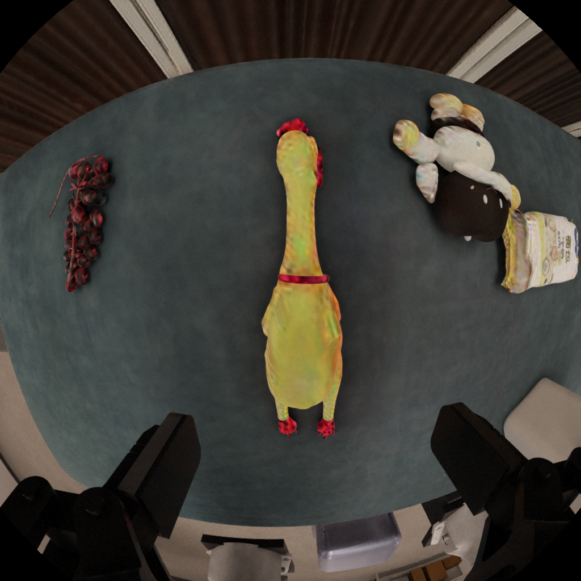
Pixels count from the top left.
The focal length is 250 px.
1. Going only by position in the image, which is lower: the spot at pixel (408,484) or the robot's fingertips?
The spot at pixel (408,484)
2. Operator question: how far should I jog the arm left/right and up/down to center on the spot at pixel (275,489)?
Left: 0.03 m; down: 0.27 m
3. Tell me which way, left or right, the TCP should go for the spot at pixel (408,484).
Right
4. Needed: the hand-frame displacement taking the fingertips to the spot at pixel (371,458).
Right: 0.10 m; down: 0.21 m; forward: 0.17 m
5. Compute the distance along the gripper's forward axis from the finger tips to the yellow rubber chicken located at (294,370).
0.10 m
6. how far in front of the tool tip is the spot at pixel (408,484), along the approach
0.17 m
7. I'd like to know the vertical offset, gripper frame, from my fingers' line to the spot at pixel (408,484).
Down: 0.30 m
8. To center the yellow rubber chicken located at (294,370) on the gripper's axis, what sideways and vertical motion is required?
Left: 0.01 m; down: 0.03 m
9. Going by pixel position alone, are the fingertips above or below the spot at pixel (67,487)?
Above
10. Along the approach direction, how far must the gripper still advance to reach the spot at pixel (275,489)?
0.17 m
